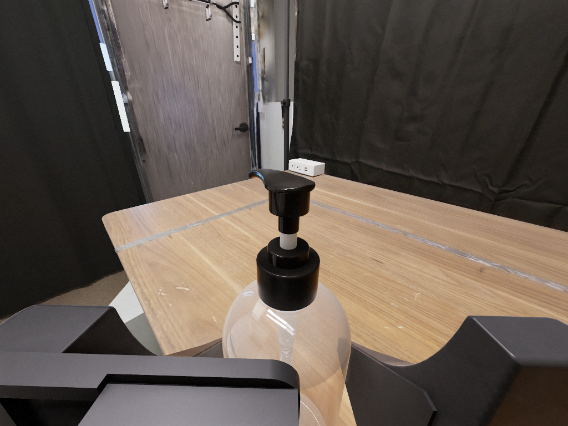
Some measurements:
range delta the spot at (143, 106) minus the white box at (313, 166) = 0.648 meters.
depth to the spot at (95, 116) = 1.320 meters.
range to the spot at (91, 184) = 1.403 meters.
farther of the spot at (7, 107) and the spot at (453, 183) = The spot at (7, 107).
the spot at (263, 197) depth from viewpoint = 0.680 meters.
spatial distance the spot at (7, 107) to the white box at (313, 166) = 1.513 meters.
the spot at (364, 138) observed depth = 0.778 meters.
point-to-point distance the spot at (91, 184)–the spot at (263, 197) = 1.369 meters.
